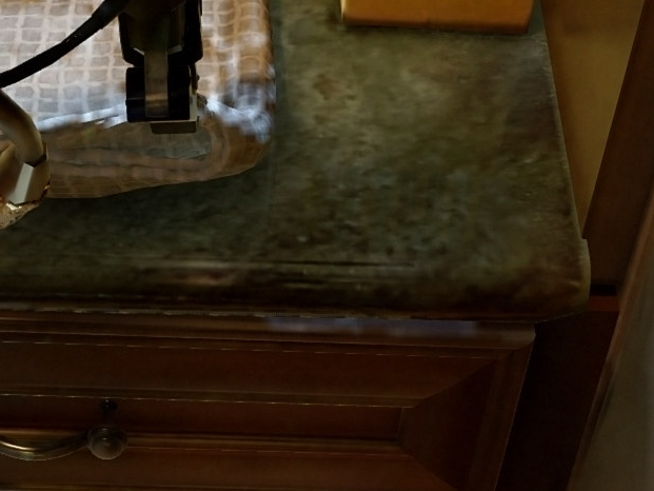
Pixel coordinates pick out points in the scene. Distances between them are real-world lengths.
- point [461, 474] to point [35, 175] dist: 75 cm
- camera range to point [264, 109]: 103 cm
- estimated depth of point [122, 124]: 96 cm
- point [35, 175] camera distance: 42 cm
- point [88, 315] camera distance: 104 cm
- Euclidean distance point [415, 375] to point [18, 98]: 25 cm
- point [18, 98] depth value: 104 cm
